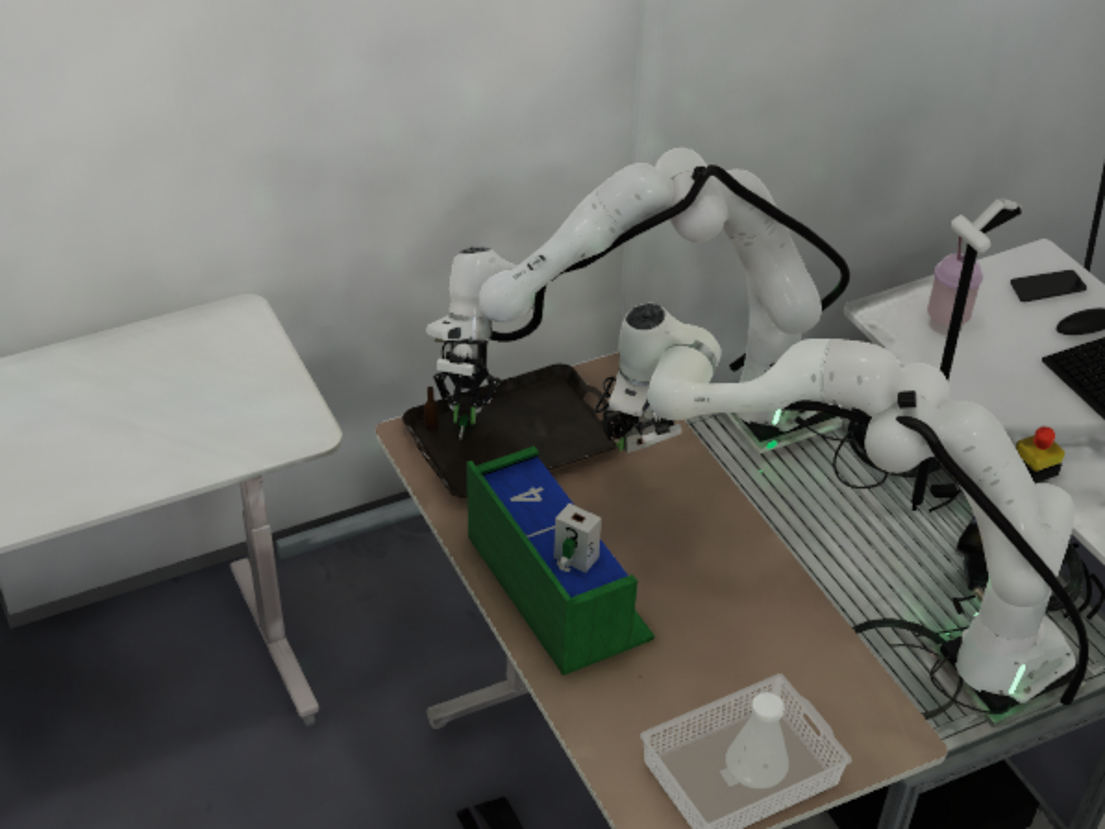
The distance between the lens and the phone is 3.8 meters.
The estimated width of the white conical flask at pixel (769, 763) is 0.1 meters.
